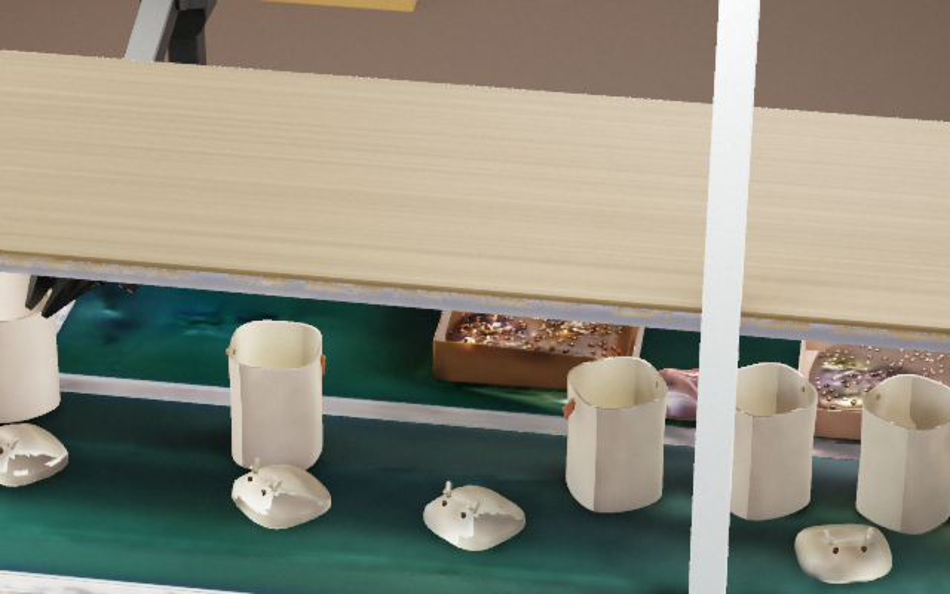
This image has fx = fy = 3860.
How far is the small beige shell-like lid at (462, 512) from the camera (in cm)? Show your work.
True size ~ 9.7 cm
Opposite edges: (435, 499), (511, 537)
Size in the image = sqrt((511 - 435)**2 + (537 - 499)**2) = 85 px
Distance from the camera = focal length * true size / size in the image = 3860 * 9.7 / 85 = 440.5 cm
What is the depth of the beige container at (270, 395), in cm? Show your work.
True size ~ 10.5 cm
Opposite edges: (231, 395), (322, 395)
Size in the image = 322 - 231 = 91 px
Distance from the camera = focal length * true size / size in the image = 3860 * 10.5 / 91 = 445.4 cm
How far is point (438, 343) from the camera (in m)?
4.597
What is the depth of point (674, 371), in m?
4.567
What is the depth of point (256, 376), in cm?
438.6
